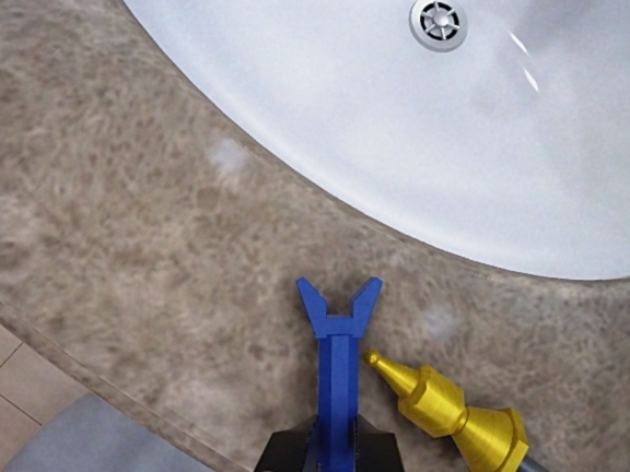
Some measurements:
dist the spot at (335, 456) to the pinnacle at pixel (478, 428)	6 cm
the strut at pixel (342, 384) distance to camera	14 cm
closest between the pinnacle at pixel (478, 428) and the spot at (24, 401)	the pinnacle at pixel (478, 428)
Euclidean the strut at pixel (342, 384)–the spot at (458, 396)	5 cm
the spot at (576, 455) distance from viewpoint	16 cm
